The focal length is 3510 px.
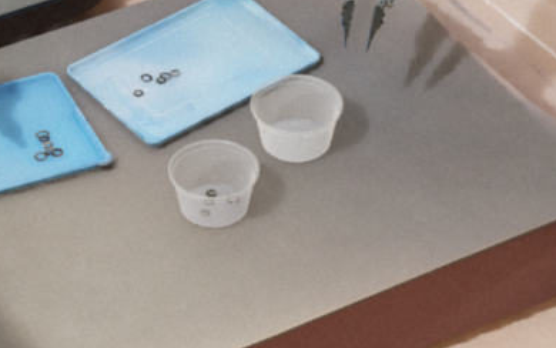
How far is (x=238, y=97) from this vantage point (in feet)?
15.51

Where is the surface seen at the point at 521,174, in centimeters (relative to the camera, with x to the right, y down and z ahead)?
(31.9, 0.1, 461.7)

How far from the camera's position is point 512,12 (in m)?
5.15

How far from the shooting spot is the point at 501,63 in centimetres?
506.2

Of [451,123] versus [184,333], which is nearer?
[184,333]

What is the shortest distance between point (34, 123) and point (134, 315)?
15.70 inches

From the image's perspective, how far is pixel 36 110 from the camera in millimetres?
4703

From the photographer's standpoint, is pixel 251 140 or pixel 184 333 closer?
pixel 184 333

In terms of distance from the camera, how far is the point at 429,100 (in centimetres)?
473.2

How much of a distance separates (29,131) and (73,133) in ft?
0.19

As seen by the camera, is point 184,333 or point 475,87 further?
point 475,87

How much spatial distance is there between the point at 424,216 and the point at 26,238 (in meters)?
0.52

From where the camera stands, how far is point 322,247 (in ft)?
14.78

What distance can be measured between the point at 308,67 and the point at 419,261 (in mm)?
410

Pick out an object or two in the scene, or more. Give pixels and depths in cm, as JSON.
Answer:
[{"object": "clear tub", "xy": [214, 156], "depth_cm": 457.3}]

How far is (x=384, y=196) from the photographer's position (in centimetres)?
458.2

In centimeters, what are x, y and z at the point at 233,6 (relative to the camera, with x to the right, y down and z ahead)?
(-6.2, -23.3, 487.9)

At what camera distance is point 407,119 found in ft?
15.43
